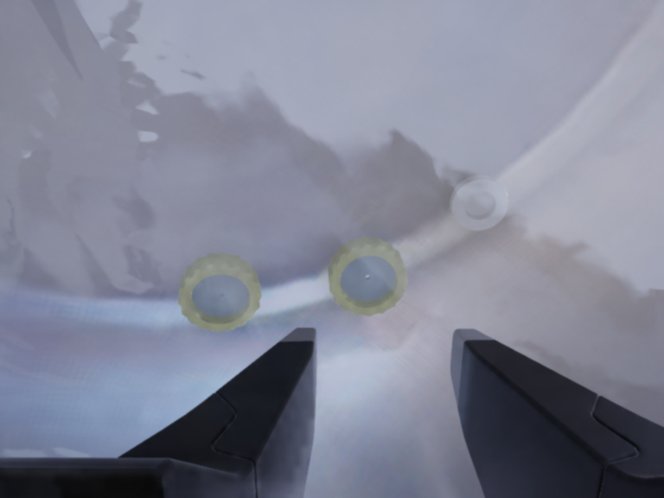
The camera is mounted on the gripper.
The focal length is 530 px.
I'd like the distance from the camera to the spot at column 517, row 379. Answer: 79 millimeters
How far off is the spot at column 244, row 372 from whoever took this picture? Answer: 82 millimeters
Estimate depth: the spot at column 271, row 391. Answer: 74 millimeters
